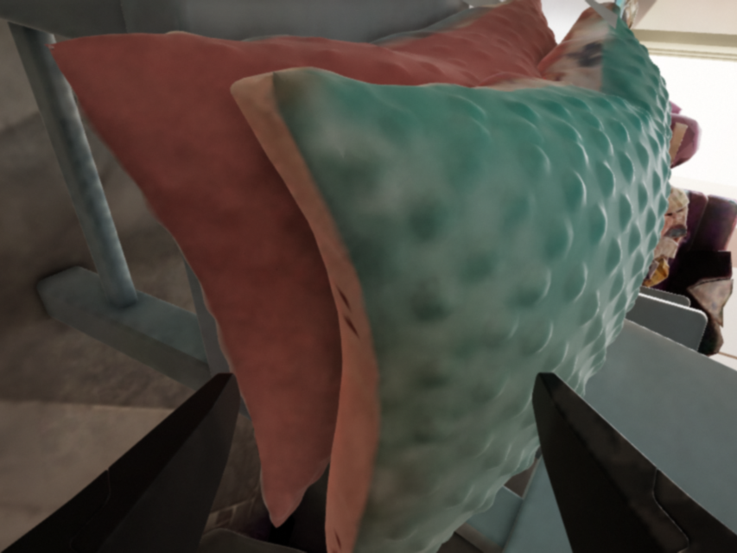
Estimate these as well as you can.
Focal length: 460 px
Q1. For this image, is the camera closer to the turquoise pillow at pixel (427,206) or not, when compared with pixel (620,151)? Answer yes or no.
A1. yes

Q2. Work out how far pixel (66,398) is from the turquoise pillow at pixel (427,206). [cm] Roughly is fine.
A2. 55 cm

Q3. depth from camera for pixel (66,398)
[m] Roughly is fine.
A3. 0.52 m

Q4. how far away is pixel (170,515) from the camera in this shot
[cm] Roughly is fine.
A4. 9 cm

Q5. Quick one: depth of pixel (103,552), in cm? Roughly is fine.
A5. 7 cm

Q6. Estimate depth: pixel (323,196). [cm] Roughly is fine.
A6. 11 cm

